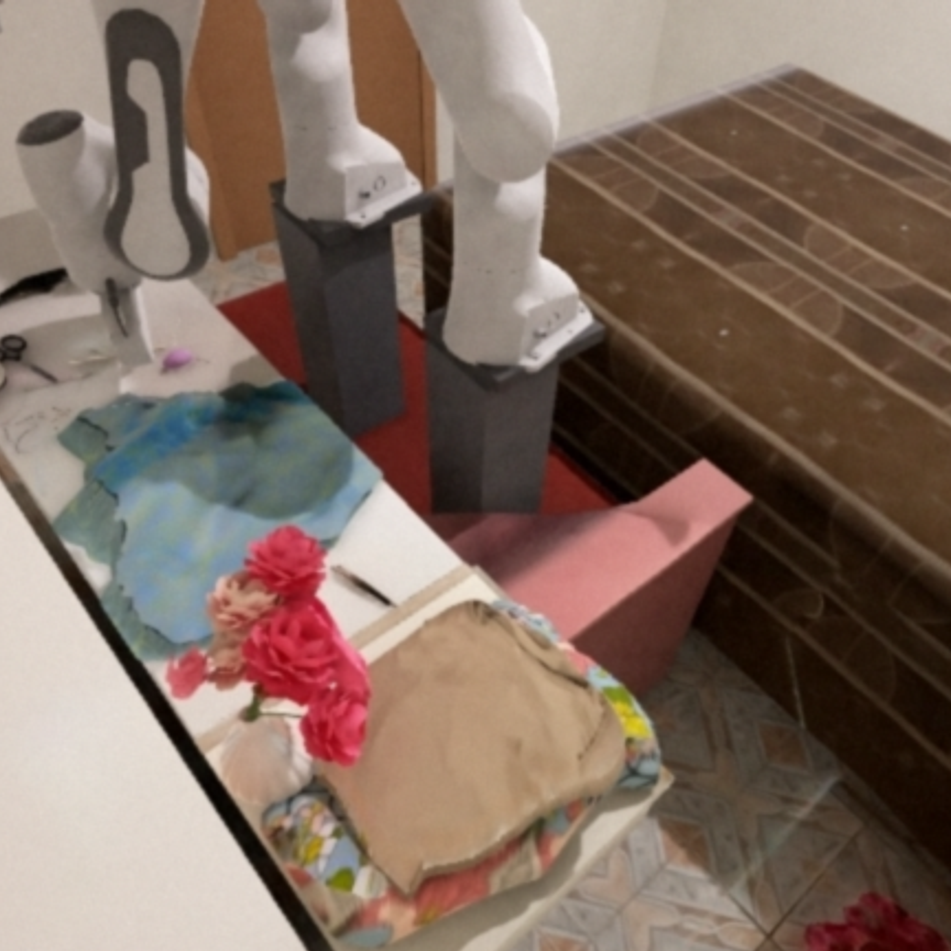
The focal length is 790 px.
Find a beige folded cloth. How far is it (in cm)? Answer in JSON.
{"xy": [461, 745], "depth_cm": 67.1}
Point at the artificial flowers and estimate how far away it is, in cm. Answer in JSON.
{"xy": [274, 635], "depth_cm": 60.0}
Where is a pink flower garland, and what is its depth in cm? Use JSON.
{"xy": [879, 914], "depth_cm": 156.1}
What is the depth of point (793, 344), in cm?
150.7
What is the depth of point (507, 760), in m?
0.668
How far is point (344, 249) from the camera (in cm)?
128.4
